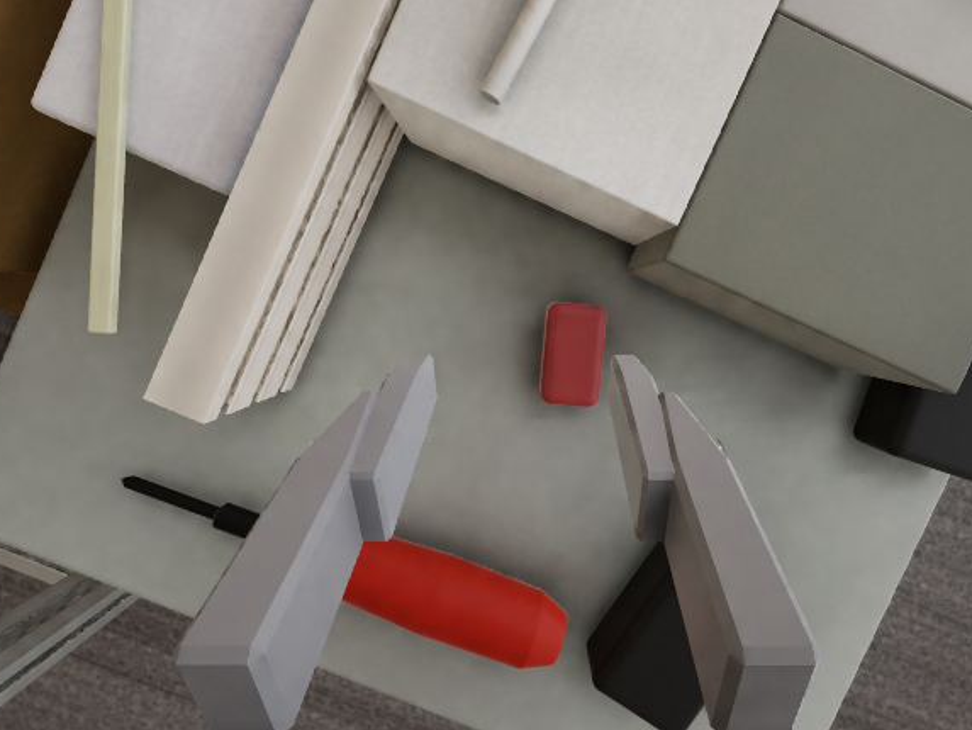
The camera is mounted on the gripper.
> From the wrist camera view, how far is the grey box seen at 837,201 from the fingertips?
5.2 inches
> What's the approach distance from the fingertips to the red box seen at 579,342?
2.9 inches
> Please give the horizontal and the vertical move that line up the jaws with the red screwdriver seen at 470,618.
1.0 inches to the left / 5.3 inches down
> Sideways, where's the pale yellow-green strip seen at 106,309 compared to the fingertips?
5.9 inches to the left
